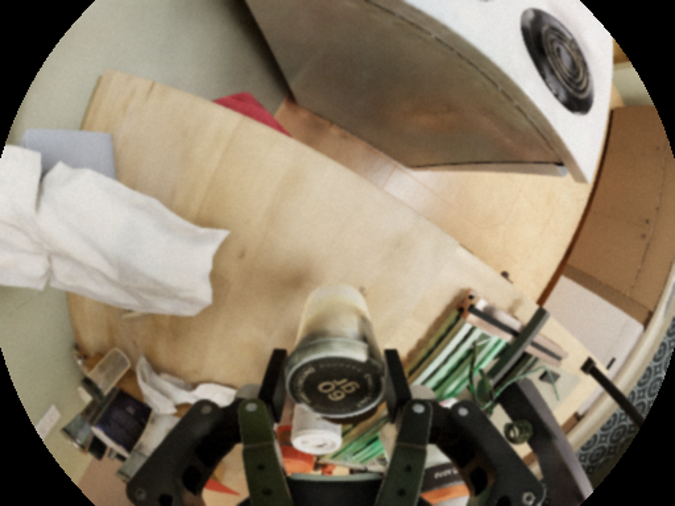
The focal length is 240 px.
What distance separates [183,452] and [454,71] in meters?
0.428

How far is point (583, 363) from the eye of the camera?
40.9 cm

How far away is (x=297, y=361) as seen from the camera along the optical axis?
10.3 centimetres

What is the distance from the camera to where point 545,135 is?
21.7 cm

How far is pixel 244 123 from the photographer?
0.197m

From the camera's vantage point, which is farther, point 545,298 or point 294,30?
point 545,298

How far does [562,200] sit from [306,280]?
1.848 m

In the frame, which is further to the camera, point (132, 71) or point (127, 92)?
point (132, 71)

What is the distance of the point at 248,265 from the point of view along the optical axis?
0.242m

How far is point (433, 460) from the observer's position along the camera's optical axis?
0.763ft

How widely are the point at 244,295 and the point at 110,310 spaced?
0.887ft

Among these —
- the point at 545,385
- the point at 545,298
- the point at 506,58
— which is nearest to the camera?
the point at 506,58

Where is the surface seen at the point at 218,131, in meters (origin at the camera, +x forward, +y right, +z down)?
(0.198, -0.118, -0.121)

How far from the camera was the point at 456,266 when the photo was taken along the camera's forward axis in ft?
0.996

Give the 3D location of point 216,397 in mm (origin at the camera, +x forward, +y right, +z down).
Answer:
(305, -193, 231)

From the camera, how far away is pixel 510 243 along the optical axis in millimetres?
1206
